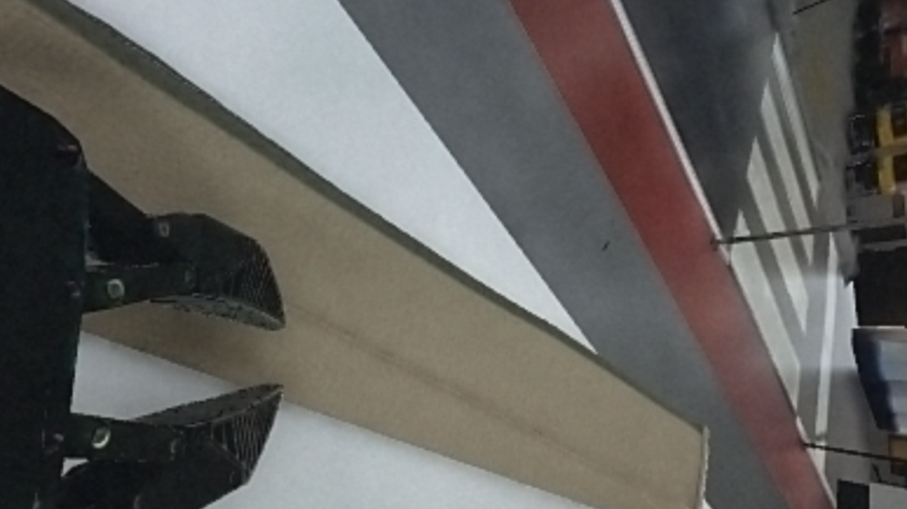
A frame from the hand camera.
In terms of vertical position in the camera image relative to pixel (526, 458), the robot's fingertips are further up.
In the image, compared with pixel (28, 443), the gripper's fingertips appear higher.
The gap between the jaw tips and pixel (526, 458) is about 8.9 inches.
